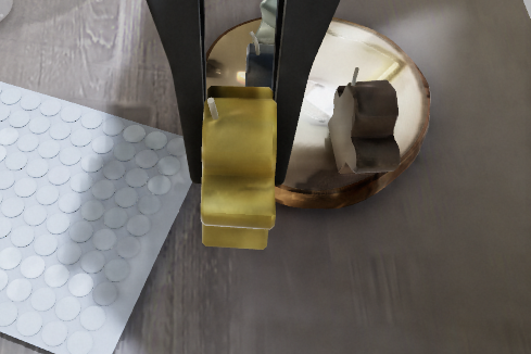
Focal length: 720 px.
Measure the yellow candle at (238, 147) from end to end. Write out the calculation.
True span ≈ 4.6 cm
Endpoints: (237, 247), (240, 87)
Apparent span = √((240 - 237)² + (247 - 87)²) = 160 px
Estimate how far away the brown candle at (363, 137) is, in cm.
27.7
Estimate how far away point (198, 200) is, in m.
0.314
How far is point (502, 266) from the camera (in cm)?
29.0
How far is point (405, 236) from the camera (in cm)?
30.0
